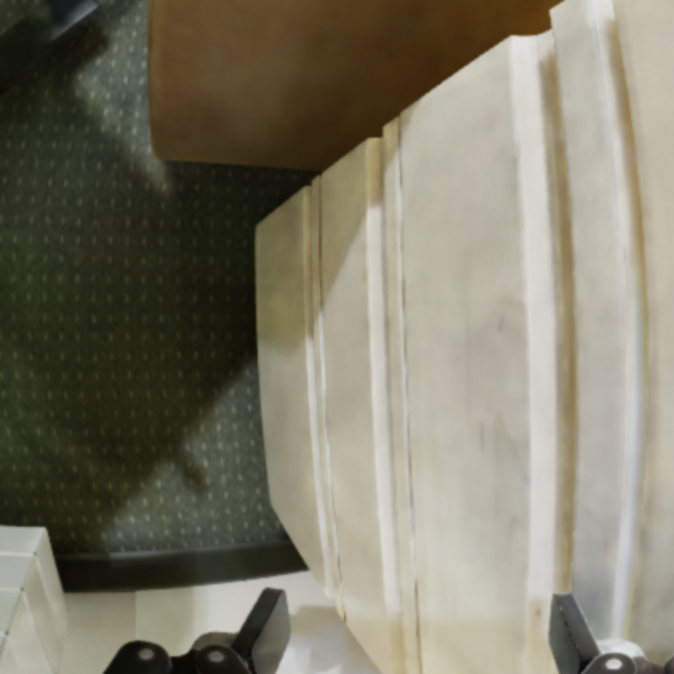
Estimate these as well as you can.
Input: Depth of the drawer located at 365,447 from the viewer?
Output: approx. 31.8 centimeters
Input: Please compare the spot at 601,196 and the spot at 143,516 and say which is nearer to the camera.
Output: the spot at 601,196
Input: How distant is the spot at 629,207 from the spot at 143,516?
Output: approx. 77.9 centimeters
Input: quick check: the spot at 317,564 or the spot at 633,2 closer to cam?
Output: the spot at 633,2
